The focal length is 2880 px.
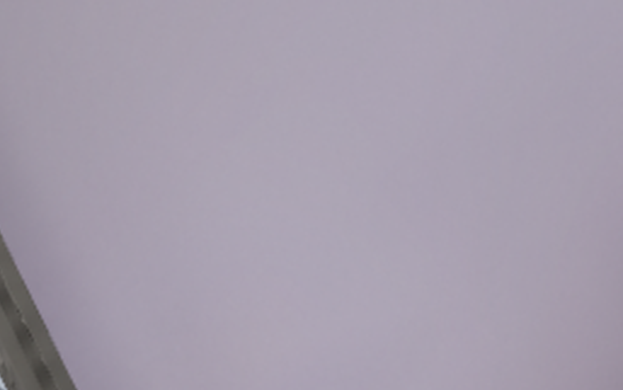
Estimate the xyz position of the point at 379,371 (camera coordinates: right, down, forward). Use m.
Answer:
(0.060, 0.156, 2.545)

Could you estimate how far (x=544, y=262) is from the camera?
8.628 ft

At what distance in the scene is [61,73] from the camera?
2227 mm

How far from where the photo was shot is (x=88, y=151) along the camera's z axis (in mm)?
2267

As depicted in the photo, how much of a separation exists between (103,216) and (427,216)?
1.140ft

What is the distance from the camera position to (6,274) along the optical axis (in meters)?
2.196

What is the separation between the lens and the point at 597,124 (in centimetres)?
261.4

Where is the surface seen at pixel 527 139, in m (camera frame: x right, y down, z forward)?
(0.192, -0.050, 2.564)

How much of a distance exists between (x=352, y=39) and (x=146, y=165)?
0.711 feet

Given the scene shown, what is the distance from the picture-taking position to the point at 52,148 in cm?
224.5

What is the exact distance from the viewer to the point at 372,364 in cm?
253.6

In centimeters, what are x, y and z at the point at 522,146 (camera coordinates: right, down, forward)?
(18.8, -4.3, 256.3)

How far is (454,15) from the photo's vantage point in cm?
246.1

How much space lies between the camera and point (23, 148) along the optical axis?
2228mm
